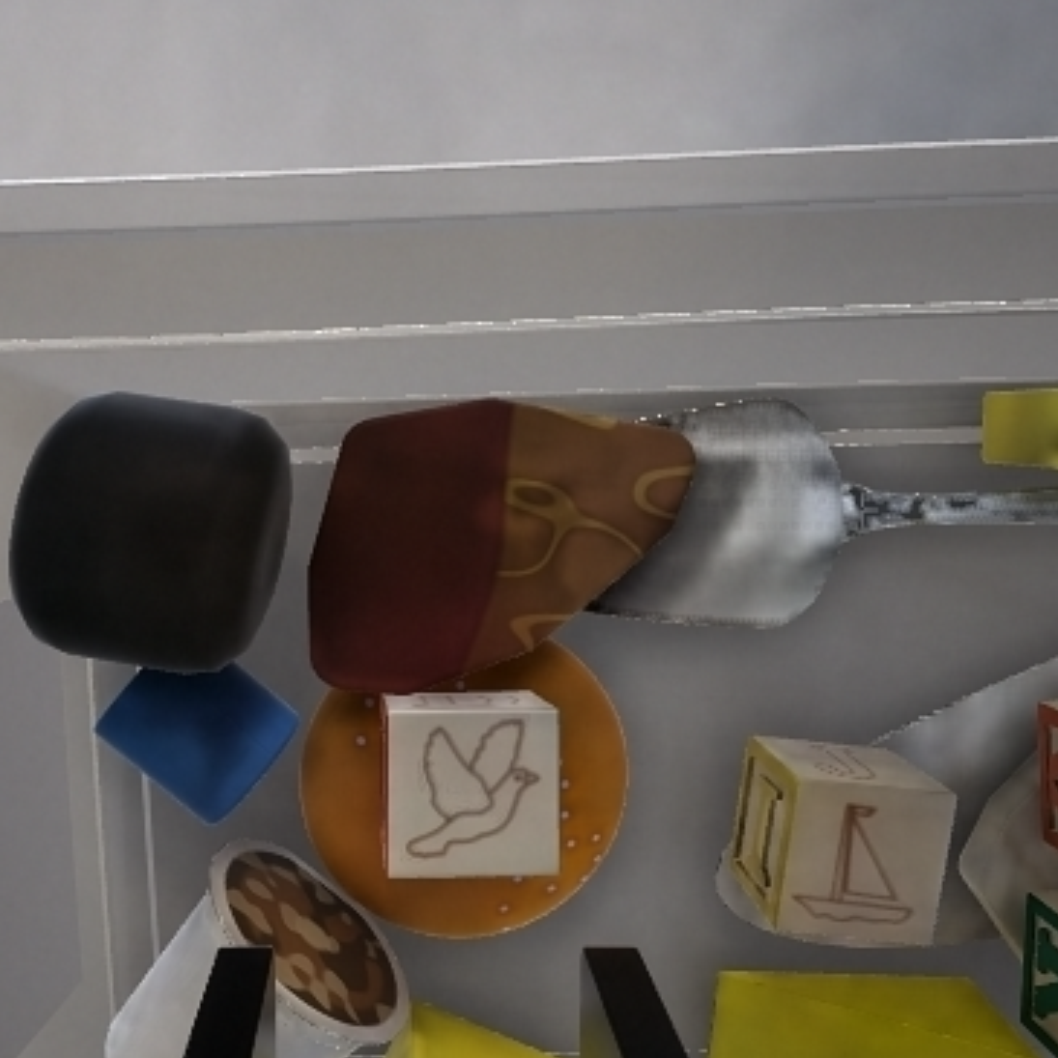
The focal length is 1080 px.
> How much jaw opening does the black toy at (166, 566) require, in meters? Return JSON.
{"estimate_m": 0.050}
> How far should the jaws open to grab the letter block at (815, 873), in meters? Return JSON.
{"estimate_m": 0.041}
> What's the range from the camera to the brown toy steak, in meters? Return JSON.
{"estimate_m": 0.214}
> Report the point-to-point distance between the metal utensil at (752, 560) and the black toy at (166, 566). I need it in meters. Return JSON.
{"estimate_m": 0.122}
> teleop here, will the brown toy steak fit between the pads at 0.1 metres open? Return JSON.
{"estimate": true}
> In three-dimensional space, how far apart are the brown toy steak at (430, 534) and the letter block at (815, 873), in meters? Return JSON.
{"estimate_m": 0.097}
